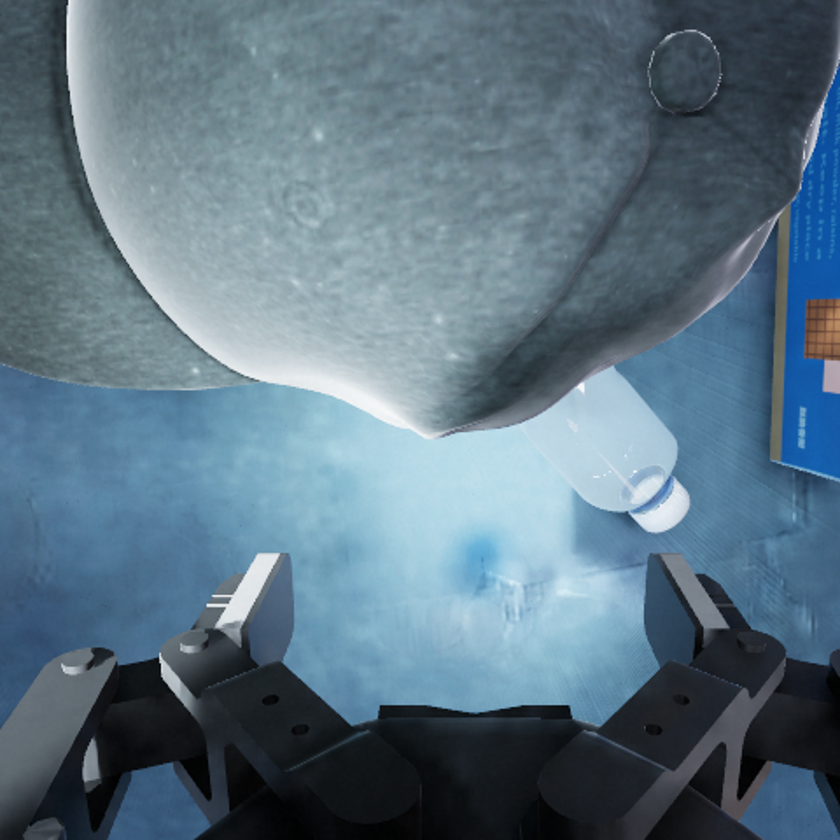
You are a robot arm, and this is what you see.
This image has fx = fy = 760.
Straight-line range from the fingertips to the spot at (737, 310): 0.322 m.
To be level with the spot at (247, 466), the gripper must still advance 0.207 m.
